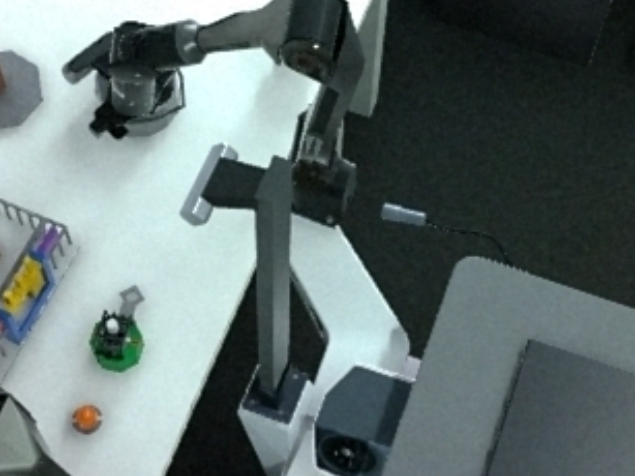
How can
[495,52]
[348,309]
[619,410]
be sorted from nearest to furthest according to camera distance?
[619,410]
[348,309]
[495,52]

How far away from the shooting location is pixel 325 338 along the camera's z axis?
205.8 centimetres

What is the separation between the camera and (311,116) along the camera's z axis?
5.817ft

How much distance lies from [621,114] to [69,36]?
1339mm

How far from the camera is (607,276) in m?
2.808

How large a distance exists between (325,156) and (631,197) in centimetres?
124.5

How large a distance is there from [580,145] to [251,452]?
963 mm

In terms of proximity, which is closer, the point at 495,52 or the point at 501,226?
the point at 501,226

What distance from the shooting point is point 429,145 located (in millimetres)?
2936

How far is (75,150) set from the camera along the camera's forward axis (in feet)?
6.743

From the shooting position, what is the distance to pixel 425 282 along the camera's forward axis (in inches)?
110.02

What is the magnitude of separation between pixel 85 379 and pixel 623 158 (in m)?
1.462

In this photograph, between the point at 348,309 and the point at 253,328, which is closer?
the point at 348,309

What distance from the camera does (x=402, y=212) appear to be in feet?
6.513

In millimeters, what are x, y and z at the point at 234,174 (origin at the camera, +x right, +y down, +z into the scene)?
(-82, -63, 1367)

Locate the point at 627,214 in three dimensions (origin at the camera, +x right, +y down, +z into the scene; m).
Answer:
(0.646, -0.050, 2.872)

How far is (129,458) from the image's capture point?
184.9 centimetres
